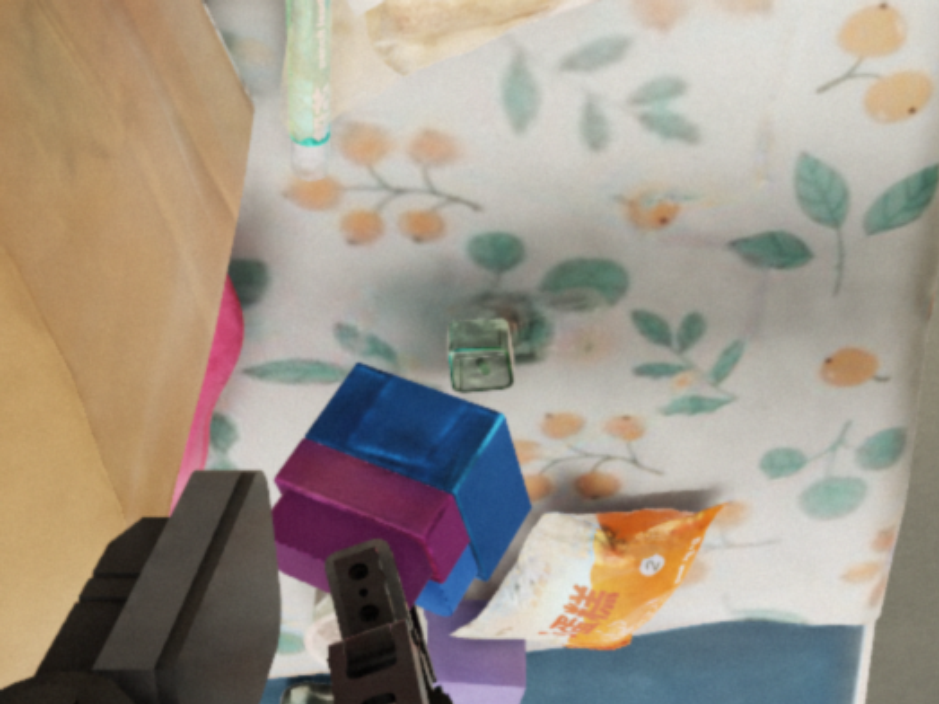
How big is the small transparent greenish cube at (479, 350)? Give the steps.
Actual size ≈ 2.9 cm
Endpoints: (478, 320), (482, 391)
Apparent size = √((482 - 478)² + (391 - 320)²) = 71 px
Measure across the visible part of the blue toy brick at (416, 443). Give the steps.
Actual size ≈ 8.9 cm
Endpoints: (364, 364), (497, 567)
Apparent size = √((497 - 364)² + (567 - 364)²) = 243 px
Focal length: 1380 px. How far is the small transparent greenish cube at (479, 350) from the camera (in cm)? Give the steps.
Distance = focal length × actual size / apparent size = 1380 × 2.9 / 71 = 56.4 cm
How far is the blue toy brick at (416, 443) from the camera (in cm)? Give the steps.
Distance = focal length × actual size / apparent size = 1380 × 8.9 / 243 = 50.5 cm
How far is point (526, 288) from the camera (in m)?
0.545
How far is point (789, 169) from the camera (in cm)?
50.5
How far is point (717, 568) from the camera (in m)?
0.696
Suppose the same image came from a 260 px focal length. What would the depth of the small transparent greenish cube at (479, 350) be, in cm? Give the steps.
Distance = focal length × actual size / apparent size = 260 × 2.9 / 71 = 10.6 cm
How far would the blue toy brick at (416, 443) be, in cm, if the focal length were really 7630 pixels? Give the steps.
Distance = focal length × actual size / apparent size = 7630 × 8.9 / 243 = 279.5 cm
